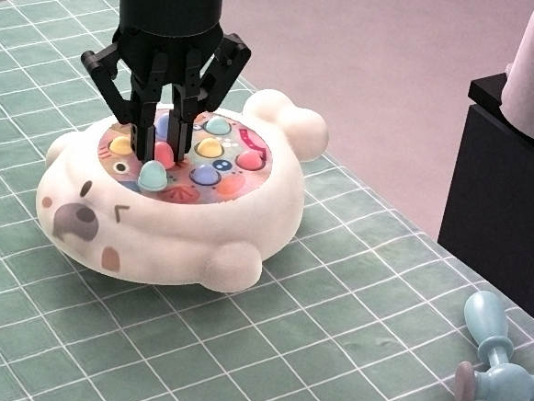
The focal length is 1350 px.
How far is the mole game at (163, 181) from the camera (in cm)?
107.6
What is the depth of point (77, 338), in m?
1.013
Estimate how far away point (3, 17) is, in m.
1.401
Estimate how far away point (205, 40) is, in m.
1.011
